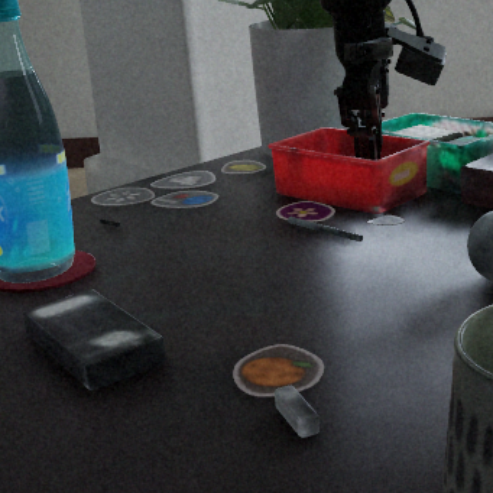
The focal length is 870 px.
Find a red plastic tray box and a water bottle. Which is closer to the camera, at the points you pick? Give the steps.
Red plastic tray box: pixel (343, 177), depth: about 84.8 cm
Water bottle: pixel (13, 191), depth: about 68.7 cm
Depths: 68.7 < 84.8
Closer: water bottle
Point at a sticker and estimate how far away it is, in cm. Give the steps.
Position in the image: (276, 372)
Opposite edges: (234, 378), (322, 361)
Apparent size = sqrt((322 - 234)^2 + (378 - 361)^2) = 90 px
Physical size: about 5.7 cm
Distance from the camera = focal length * physical size / apparent size = 870 * 5.7 / 90 = 55.1 cm
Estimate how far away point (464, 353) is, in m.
0.368
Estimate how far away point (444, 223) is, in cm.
80.0
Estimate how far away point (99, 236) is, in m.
0.825
